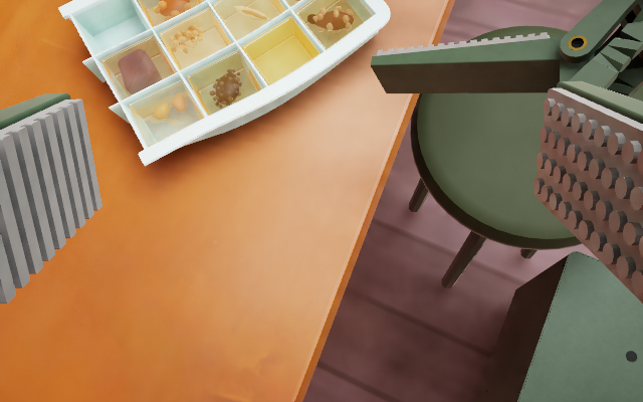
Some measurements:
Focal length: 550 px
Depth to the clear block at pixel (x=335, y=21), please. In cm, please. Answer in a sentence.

The camera is separated from the clear block at pixel (x=335, y=21) by 28.5cm.

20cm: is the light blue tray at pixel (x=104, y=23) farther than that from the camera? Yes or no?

yes

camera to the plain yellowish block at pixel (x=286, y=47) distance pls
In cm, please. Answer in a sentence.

The plain yellowish block at pixel (x=286, y=47) appears at a camera distance of 28.5cm.

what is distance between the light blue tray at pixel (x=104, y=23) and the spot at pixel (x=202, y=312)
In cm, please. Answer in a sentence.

The light blue tray at pixel (x=104, y=23) and the spot at pixel (x=202, y=312) sit about 17.5cm from each other.

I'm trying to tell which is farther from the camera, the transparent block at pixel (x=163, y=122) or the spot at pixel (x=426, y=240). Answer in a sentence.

Measured from the camera, the farther of the transparent block at pixel (x=163, y=122) and the spot at pixel (x=426, y=240) is the spot at pixel (x=426, y=240).

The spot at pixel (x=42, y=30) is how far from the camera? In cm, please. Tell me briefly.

The depth of the spot at pixel (x=42, y=30) is 32.6cm.

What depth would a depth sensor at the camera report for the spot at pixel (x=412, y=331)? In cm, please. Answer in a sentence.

Measured from the camera, the spot at pixel (x=412, y=331) is 96.3cm away.

